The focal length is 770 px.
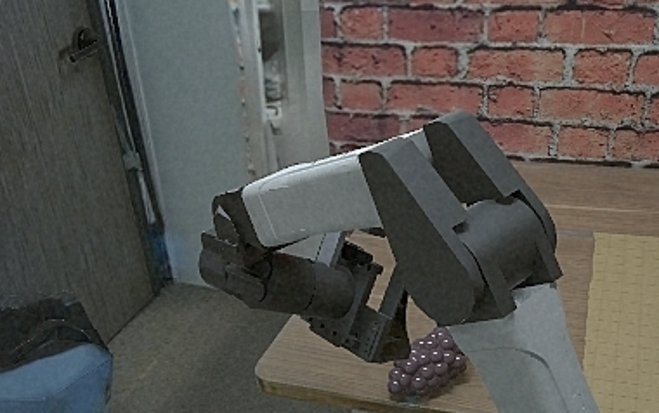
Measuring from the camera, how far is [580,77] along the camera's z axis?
1414mm

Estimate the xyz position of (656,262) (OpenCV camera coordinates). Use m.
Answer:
(0.483, 0.084, 1.133)

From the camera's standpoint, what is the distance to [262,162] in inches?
101.42

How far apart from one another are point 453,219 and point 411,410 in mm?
488

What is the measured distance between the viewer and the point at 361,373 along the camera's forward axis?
966mm

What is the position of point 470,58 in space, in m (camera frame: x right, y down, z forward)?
(0.264, -0.274, 1.470)

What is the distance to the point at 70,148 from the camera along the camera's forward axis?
2357 millimetres

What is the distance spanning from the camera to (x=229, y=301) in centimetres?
279.4

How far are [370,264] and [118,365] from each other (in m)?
1.938

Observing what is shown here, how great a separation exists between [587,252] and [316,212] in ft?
2.342

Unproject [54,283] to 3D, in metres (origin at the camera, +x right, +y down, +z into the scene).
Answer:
(-0.830, 0.236, 2.331)

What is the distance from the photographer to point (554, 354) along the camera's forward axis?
495mm

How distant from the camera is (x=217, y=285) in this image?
0.768 meters

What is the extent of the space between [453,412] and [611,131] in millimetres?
756

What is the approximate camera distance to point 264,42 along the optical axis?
7.877 ft

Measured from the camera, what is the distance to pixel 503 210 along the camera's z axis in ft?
1.661
